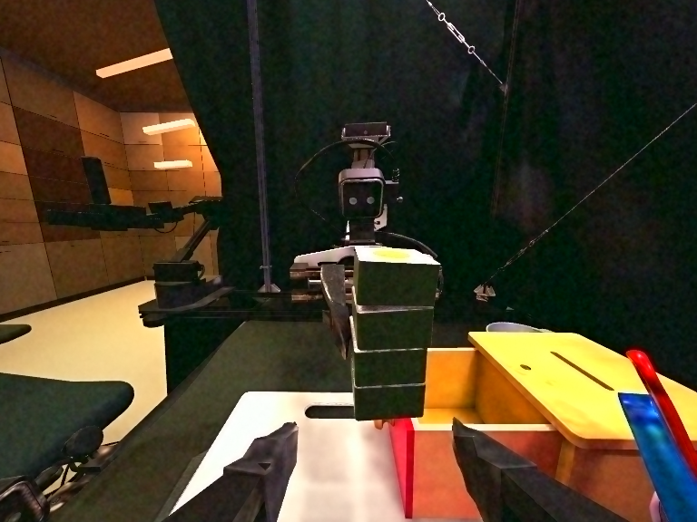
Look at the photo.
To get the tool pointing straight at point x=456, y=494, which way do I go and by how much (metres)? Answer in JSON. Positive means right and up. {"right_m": 0.080, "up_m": -0.135}
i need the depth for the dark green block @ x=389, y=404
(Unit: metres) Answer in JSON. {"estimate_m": 0.115}
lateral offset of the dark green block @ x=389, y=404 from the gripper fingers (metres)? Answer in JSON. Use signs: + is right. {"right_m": 0.012}
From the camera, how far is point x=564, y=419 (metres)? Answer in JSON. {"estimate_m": 0.166}
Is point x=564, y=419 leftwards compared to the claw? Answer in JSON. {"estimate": false}
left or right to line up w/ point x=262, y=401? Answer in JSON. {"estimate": "left"}
